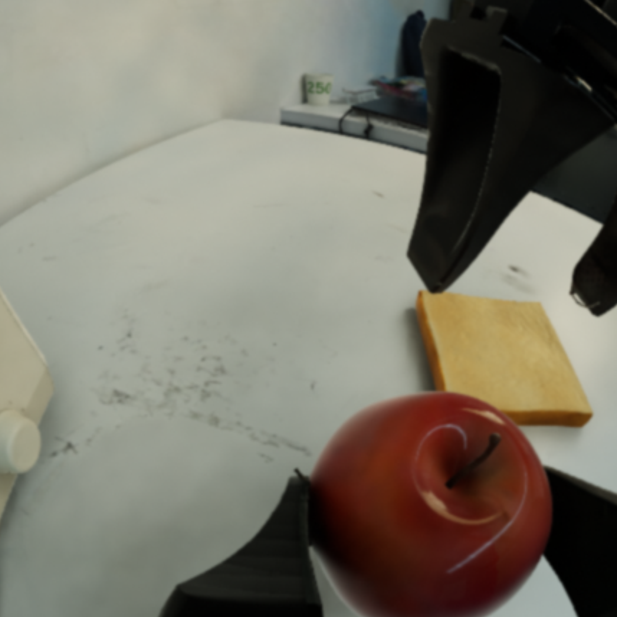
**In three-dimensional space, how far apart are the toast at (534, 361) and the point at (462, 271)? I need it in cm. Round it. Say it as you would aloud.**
Eighteen centimetres

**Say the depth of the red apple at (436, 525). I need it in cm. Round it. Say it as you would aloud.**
Seven centimetres

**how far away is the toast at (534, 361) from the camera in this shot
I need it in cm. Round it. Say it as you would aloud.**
Twenty-four centimetres

